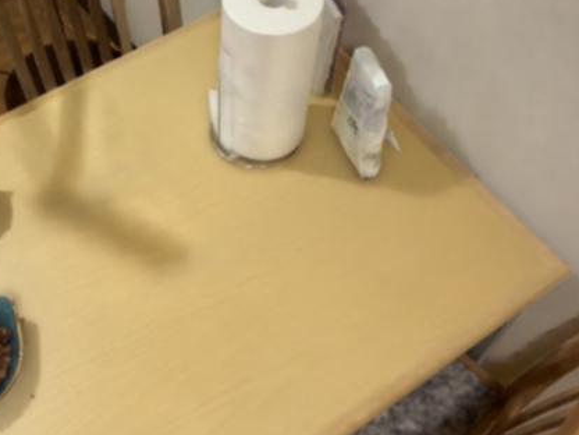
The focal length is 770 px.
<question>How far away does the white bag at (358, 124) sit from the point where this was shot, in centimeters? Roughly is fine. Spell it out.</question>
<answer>One hundred eighteen centimetres.</answer>
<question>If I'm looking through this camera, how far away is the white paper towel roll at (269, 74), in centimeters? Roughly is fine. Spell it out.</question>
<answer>One hundred eight centimetres.</answer>
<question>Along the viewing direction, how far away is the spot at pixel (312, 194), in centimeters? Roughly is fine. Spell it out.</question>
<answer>One hundred twenty-three centimetres.</answer>
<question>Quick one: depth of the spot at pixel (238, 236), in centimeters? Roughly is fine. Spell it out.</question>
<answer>One hundred eighteen centimetres.</answer>
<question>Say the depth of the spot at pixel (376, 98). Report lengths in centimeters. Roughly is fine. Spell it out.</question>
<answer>One hundred twelve centimetres.</answer>
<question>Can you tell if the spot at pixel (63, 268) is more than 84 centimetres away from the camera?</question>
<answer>Yes.</answer>
